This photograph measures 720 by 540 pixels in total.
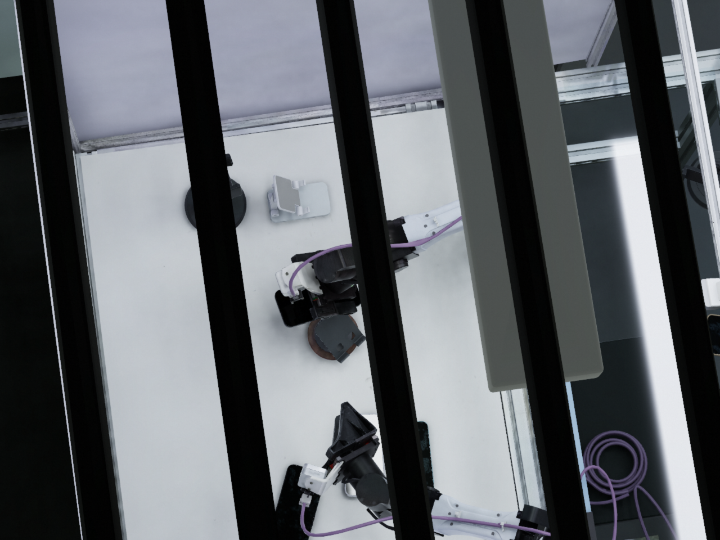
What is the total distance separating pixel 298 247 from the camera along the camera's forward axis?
4.670 m

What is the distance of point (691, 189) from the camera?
4693 millimetres

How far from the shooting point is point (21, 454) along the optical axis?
5.517 m

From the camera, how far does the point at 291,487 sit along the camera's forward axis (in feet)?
15.025

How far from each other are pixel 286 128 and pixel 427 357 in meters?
0.510

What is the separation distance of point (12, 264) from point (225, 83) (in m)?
1.269

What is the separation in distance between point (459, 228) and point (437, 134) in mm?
496

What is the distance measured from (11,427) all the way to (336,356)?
1205 millimetres

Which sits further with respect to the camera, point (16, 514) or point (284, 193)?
point (16, 514)

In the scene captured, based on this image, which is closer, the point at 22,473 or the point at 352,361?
the point at 352,361

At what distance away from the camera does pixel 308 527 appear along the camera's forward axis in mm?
4567

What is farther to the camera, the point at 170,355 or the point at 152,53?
the point at 170,355

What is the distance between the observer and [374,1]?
4144 millimetres

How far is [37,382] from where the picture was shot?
18.198ft

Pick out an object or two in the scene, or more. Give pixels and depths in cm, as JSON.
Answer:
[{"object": "phone stand", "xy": [280, 201], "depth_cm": 456.1}]

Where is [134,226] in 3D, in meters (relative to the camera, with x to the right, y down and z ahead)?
(-0.420, -0.080, 4.670)

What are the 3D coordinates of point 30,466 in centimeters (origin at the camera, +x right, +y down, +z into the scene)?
(-72.4, 43.2, 551.2)

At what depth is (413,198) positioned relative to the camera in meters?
4.693
